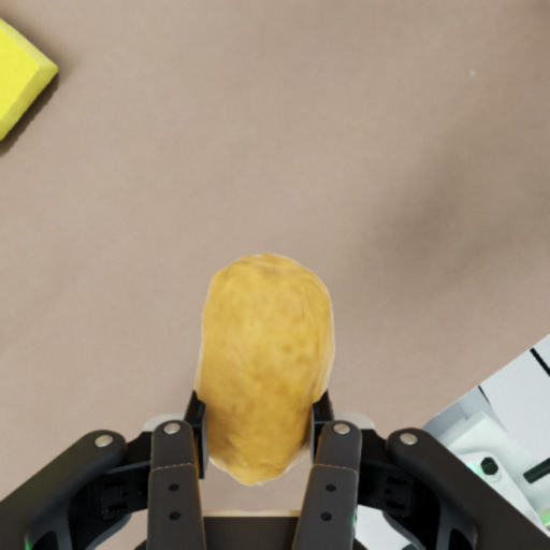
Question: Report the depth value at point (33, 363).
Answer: It's about 0.343 metres away.

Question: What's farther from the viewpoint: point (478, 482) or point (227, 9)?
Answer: Point (227, 9), by depth.

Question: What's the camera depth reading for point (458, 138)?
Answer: Somewhere near 0.284 metres.

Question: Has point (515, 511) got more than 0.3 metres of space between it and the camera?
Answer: no

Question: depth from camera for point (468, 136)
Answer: Depth: 0.284 metres.

